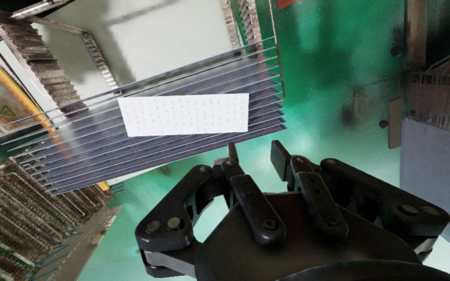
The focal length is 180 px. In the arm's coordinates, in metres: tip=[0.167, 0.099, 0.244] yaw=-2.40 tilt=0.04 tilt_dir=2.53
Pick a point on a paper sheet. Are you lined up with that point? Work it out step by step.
Paper sheet: pixel (141, 114)
Going straight down, the gripper lands at: (236, 108)
Gap right in the image ≈ -0.160 m
Gap up in the image ≈ -0.005 m
Image right, in the arm's axes = (cos(yaw), sin(yaw)) = (cos(-2.40), sin(-2.40)) = (-0.737, -0.675)
Image up, in the arm's axes = (-sin(yaw), cos(yaw)) = (0.675, -0.737)
Move = gap right × image right + gap up × image up = -0.160 × (-0.737, -0.675) + (-0.005) × (0.675, -0.737) = (0.115, 0.112) m
Target = tip + move = (0.167, 0.099) + (0.115, 0.112) = (0.282, 0.211) m
Length of the move = √(0.115² + 0.112²) = 0.161 m
Lined up (within 0.02 m)? 0.161 ≥ 0.02, so no
